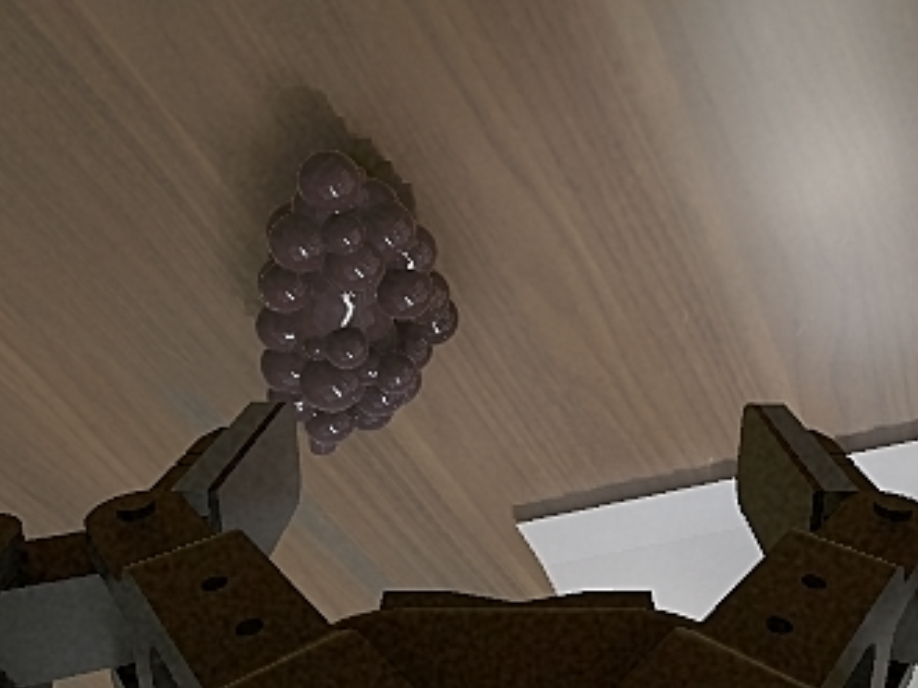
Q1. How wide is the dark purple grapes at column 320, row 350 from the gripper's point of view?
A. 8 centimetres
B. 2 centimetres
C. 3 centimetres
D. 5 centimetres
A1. A

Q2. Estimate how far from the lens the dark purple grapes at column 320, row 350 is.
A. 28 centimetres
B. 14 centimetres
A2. A

